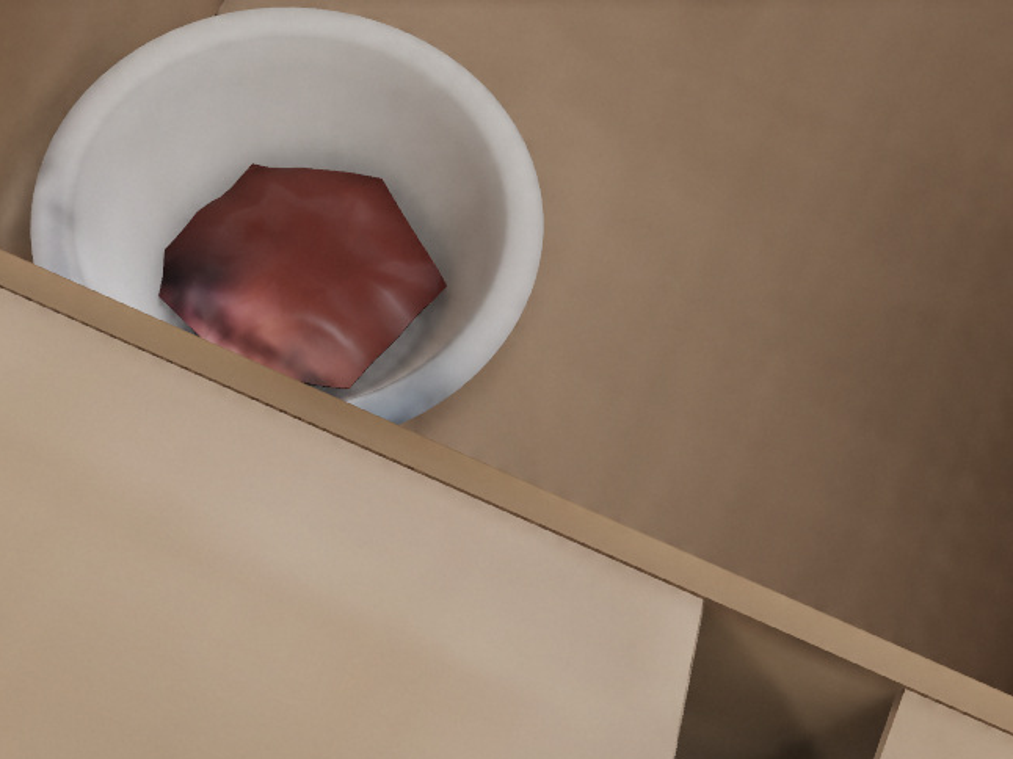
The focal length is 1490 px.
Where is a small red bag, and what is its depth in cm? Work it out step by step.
Location: (246, 275)
Opposite edges: (224, 193), (385, 349)
Apparent span = sqrt((385 - 224)^2 + (349 - 193)^2) = 224 px
Actual span: about 7.0 cm
Depth = focal length * actual span / apparent span = 1490 * 7.0 / 224 = 46.6 cm
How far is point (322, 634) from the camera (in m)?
0.150
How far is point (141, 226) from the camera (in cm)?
43.4
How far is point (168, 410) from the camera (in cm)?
15.4
